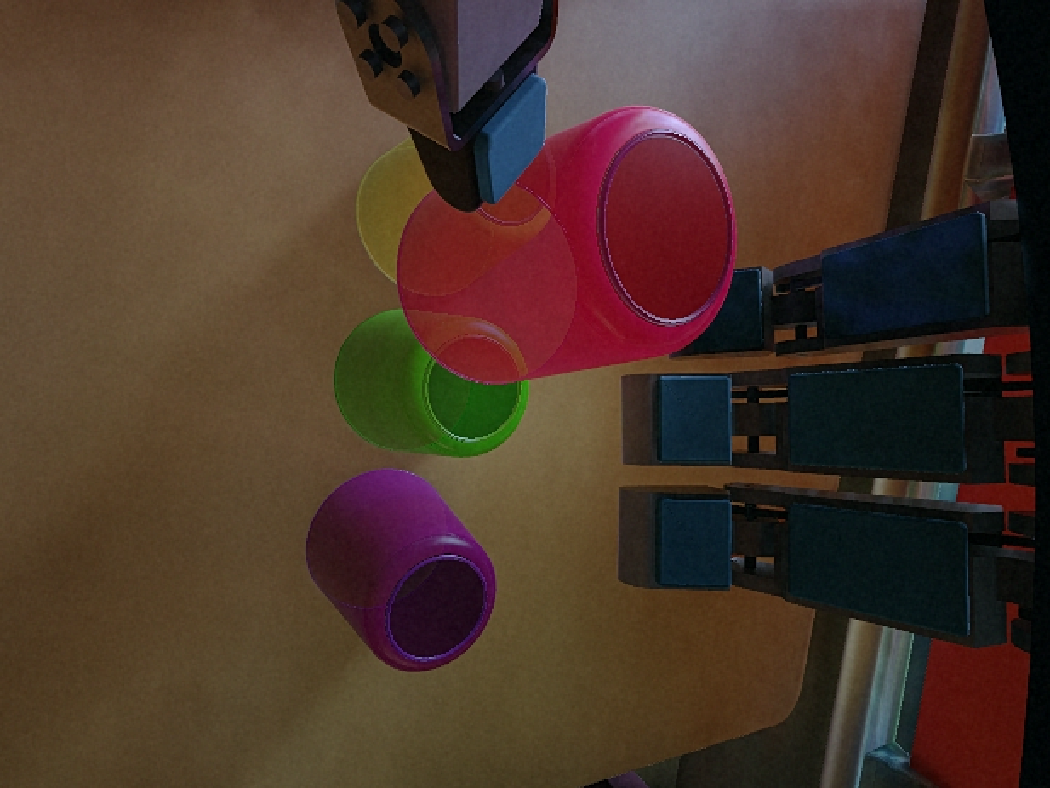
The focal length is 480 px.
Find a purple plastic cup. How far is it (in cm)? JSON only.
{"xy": [378, 531], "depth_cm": 19.8}
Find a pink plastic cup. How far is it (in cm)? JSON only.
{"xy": [533, 291], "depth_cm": 11.0}
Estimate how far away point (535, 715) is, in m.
0.326
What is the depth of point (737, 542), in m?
0.126
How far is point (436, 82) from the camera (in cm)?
7.4
